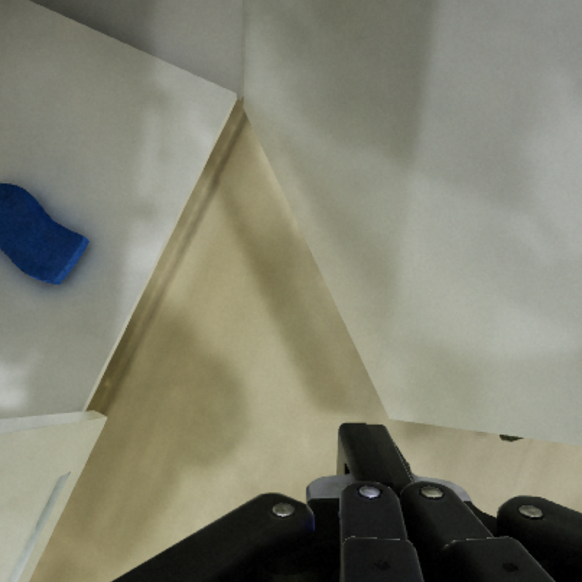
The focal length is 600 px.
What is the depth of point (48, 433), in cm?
48.1
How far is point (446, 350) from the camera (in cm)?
44.0
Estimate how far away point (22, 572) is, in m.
0.617
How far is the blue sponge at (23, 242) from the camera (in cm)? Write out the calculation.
True span ≈ 6.6 cm
Edges: (11, 261), (45, 210)
Span in the image = √((45 - 11)² + (261 - 210)²) = 61 px
Distance from the camera = focal length · true span / span in the image = 600 · 6.6 / 61 = 64.9 cm
